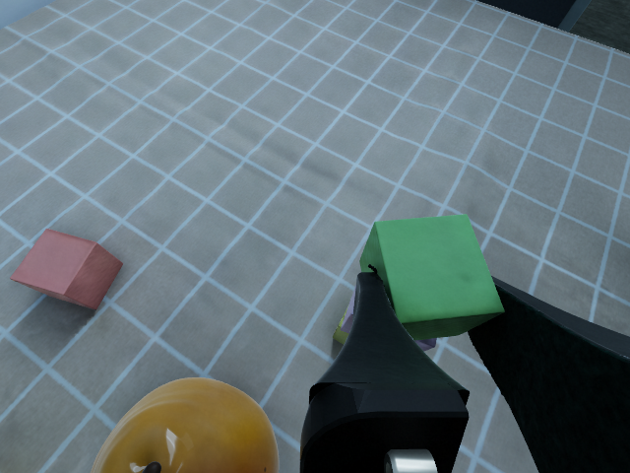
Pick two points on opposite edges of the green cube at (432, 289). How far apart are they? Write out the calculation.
Real size ≈ 4.5 cm
Opposite edges: (405, 218), (450, 336)
Size in pixels = sqrt((450 - 405)^2 + (336 - 218)^2) = 126 px
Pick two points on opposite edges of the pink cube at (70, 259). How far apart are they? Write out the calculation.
Real size ≈ 3.8 cm
Opposite edges: (55, 297), (80, 237)
Size in pixels = sqrt((80 - 55)^2 + (297 - 237)^2) = 65 px
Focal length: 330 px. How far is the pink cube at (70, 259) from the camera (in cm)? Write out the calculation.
Distance = focal length * real size / size in pixels = 330 * 3.8 / 65 = 19.3 cm
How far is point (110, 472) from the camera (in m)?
0.106
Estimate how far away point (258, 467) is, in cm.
13.5
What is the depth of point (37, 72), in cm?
31.1
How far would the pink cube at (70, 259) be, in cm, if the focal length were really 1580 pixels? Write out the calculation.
Distance = focal length * real size / size in pixels = 1580 * 3.8 / 65 = 92.4 cm
